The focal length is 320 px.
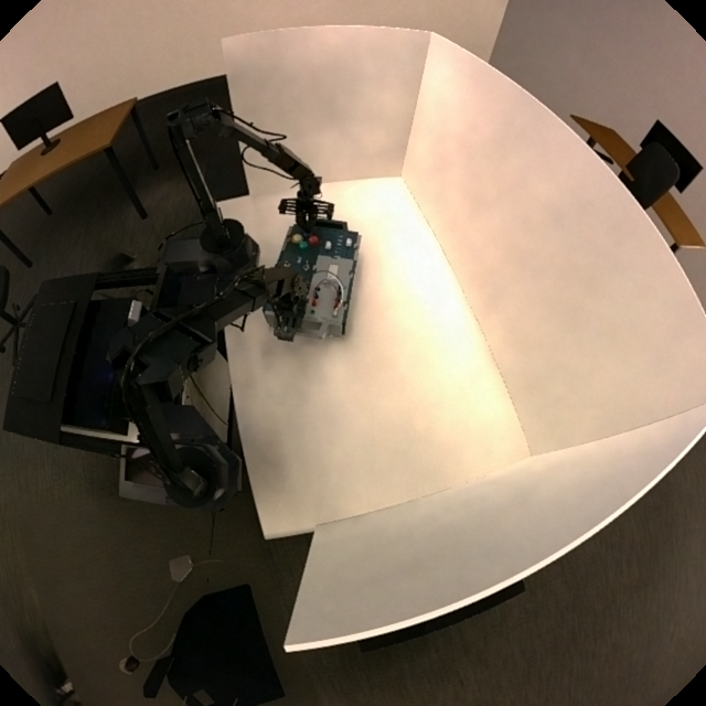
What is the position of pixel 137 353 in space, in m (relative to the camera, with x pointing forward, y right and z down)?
(0.285, -0.223, 0.001)

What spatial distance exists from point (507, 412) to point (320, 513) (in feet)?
1.88

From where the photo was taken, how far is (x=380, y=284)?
0.95 m

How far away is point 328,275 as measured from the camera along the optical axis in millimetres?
861

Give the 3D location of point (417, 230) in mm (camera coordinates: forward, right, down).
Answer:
(1052, 223, -425)

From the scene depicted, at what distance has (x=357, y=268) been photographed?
3.186ft

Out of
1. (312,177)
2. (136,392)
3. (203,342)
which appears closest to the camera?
(136,392)

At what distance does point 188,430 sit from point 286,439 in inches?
9.51

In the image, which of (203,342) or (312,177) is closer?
(203,342)

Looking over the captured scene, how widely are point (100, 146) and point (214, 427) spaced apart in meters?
1.85

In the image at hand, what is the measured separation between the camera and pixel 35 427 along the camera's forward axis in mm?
603

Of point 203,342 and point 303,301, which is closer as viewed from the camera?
point 203,342

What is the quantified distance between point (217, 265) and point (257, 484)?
0.57 metres

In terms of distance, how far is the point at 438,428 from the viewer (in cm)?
80.7

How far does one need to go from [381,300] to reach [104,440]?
0.86m

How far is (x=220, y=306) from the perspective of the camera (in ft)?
1.37

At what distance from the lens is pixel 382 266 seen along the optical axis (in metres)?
0.98

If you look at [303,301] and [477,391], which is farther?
[477,391]

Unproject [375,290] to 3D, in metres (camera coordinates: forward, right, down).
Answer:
(0.946, 0.067, -0.184)

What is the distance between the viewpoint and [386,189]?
44.20 inches

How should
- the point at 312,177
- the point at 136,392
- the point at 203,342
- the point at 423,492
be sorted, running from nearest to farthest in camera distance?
the point at 136,392 → the point at 203,342 → the point at 312,177 → the point at 423,492

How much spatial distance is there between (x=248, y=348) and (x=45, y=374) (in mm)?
655

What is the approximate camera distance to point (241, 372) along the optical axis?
82.7 centimetres
